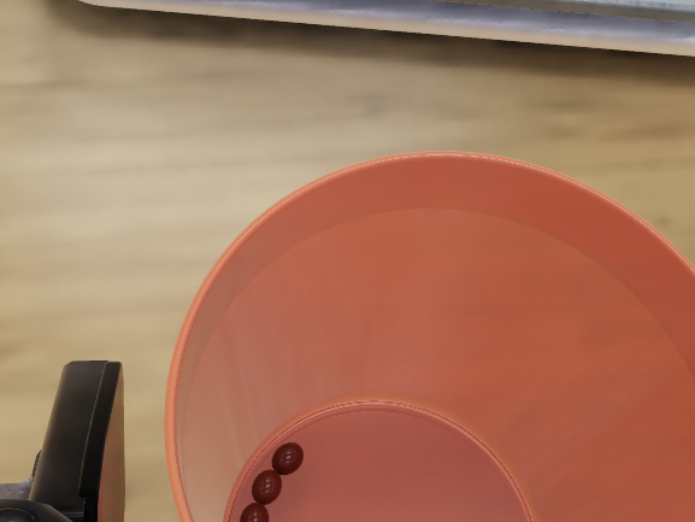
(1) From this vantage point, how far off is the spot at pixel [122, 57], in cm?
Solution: 26.6 cm
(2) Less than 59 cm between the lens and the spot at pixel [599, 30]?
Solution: yes
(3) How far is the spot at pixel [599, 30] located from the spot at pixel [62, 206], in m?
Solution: 0.117 m
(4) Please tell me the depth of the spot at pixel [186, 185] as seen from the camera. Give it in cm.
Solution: 25.5 cm
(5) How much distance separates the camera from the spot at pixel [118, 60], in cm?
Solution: 26.5 cm
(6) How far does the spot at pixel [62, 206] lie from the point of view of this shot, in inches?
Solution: 9.8 in
